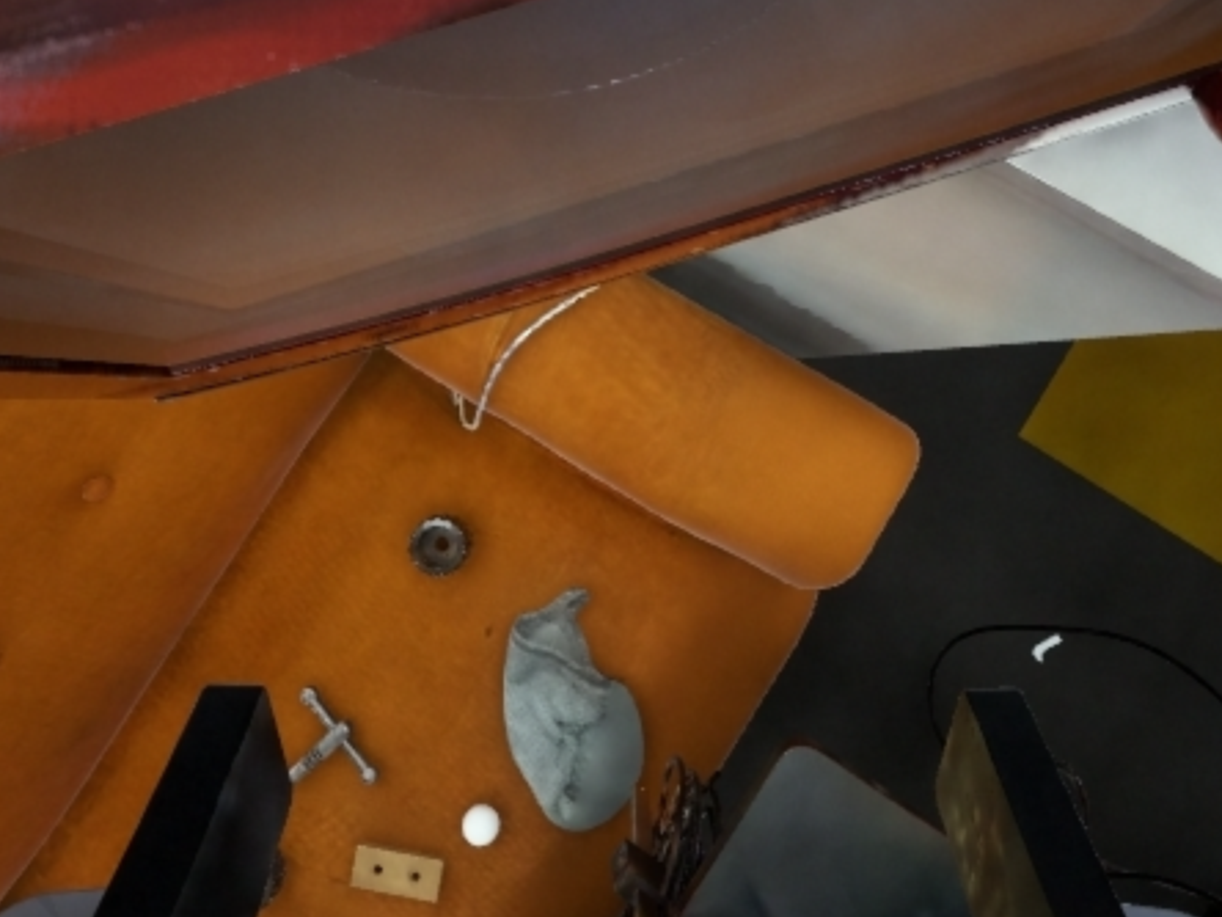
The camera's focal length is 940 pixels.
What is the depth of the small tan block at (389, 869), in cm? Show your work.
Real size ≈ 8.6 cm
Edge pixels: (355, 863), (440, 879)
Size in pixels = sqrt((440 - 355)^2 + (879 - 863)^2) = 86 px
Depth = focal length * real size / size in pixels = 940 * 8.6 / 86 = 94.0 cm
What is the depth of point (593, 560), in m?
0.957
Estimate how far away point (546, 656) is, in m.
0.933
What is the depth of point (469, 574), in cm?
96.2
